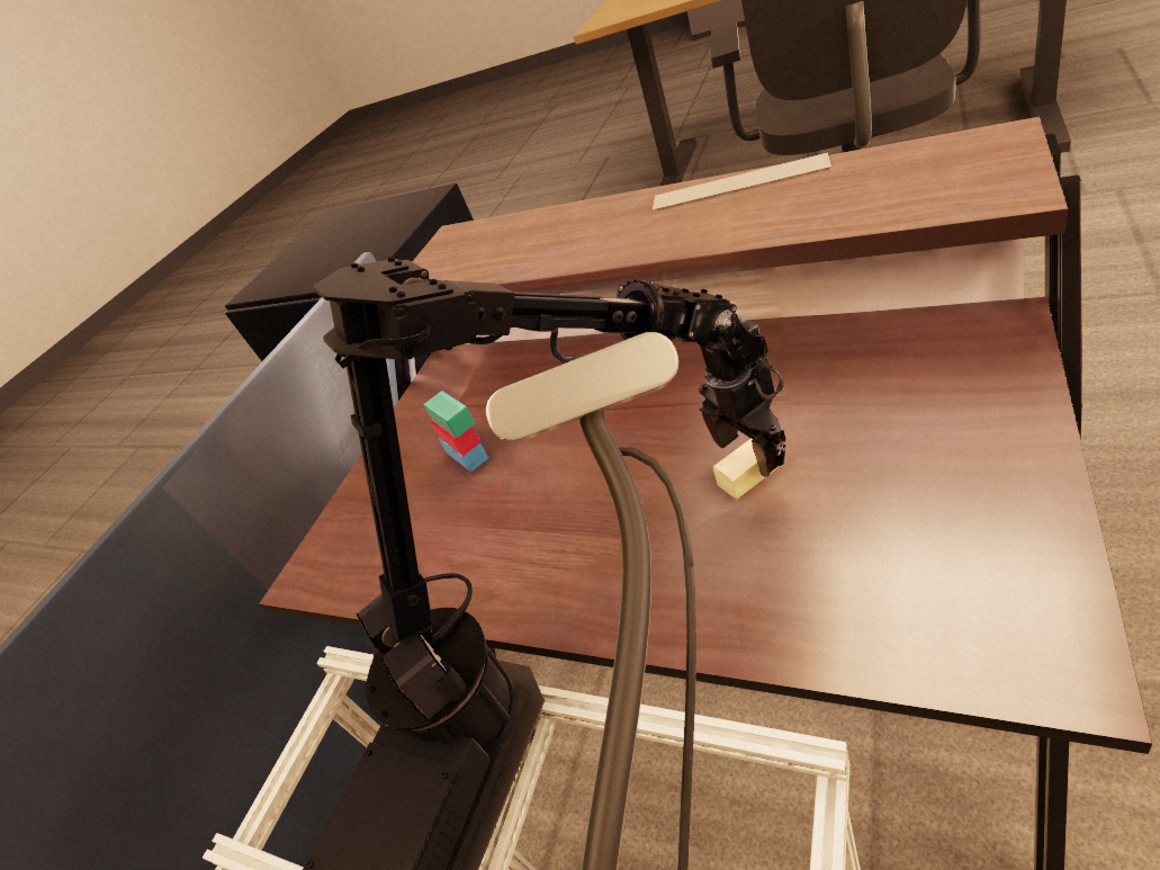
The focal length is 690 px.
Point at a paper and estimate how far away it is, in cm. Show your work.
Position in the image: (760, 175)
Opposite edges: (653, 203), (829, 159)
Size in pixels = sqrt((829 - 653)^2 + (203 - 159)^2) = 181 px
Actual size ≈ 21.5 cm
Depth = focal length * actual size / size in pixels = 690 * 21.5 / 181 = 82.0 cm
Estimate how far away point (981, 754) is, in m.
1.063
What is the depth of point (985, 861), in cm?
96.9
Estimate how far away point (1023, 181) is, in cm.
66.8
